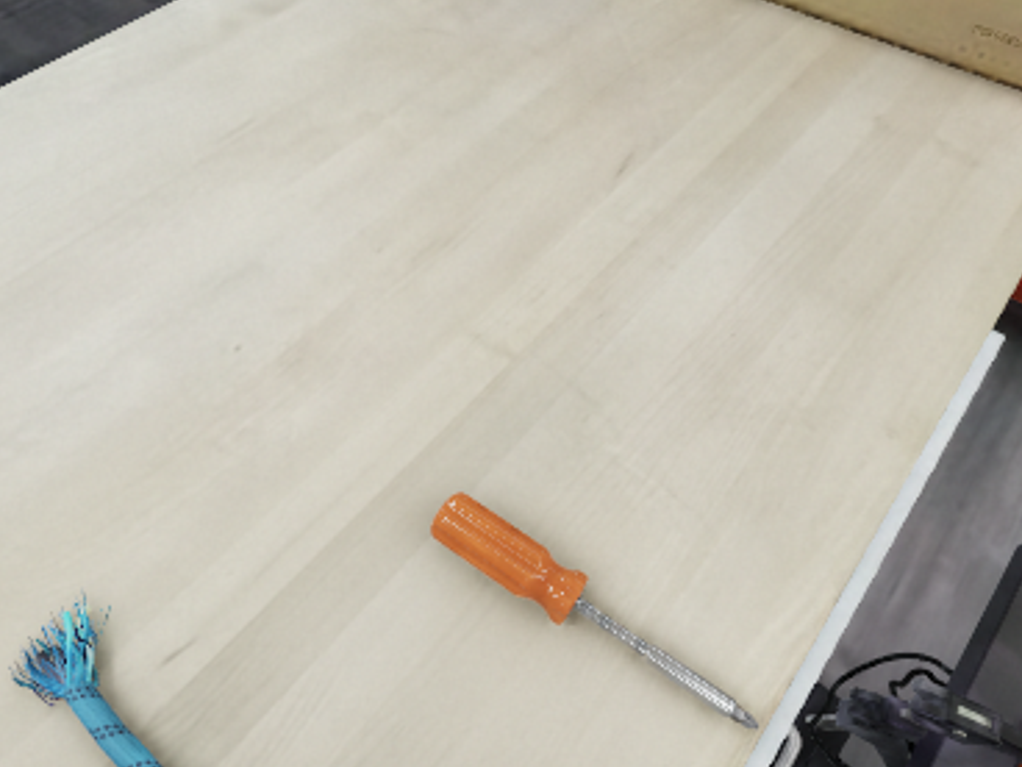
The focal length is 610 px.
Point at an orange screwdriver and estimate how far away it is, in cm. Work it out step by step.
Location: (551, 582)
Edges: (439, 511), (757, 724)
Size in the image = √((757 - 439)² + (724 - 511)²) = 383 px
Physical size ≈ 18.7 cm
Depth = focal length × physical size / size in the image = 610 × 18.7 / 383 = 29.8 cm
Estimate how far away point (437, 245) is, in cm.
46.5
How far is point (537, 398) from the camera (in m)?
0.394
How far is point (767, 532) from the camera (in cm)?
34.6
